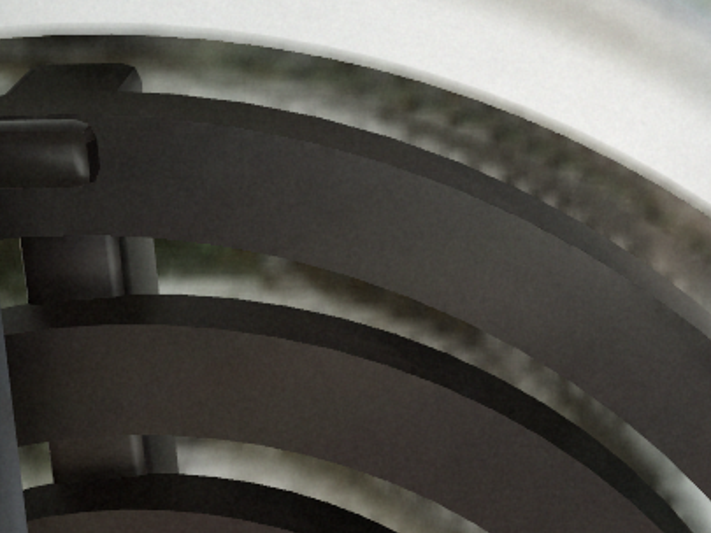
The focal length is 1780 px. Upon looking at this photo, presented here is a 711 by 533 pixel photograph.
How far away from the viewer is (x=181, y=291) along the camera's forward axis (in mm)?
111

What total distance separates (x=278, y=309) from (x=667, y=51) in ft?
0.087

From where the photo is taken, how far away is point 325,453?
0.101 meters

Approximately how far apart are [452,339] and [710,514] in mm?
21

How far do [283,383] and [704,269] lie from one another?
2.7 centimetres

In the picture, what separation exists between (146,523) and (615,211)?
0.033 meters

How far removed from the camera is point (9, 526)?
0.084 meters

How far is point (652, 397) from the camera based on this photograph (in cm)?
9.8

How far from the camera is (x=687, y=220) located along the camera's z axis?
105 millimetres

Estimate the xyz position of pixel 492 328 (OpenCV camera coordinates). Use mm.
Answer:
(7, 3, 97)

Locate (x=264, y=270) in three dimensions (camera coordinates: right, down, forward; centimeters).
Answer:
(-0.6, 0.0, 11.0)

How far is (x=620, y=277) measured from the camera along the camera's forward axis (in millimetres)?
95

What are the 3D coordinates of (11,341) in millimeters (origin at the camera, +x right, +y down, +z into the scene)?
(-19, 4, 100)

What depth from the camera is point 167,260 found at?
0.362 feet

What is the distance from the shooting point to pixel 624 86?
94mm

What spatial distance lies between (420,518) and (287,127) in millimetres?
32

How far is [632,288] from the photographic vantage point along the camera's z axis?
95mm
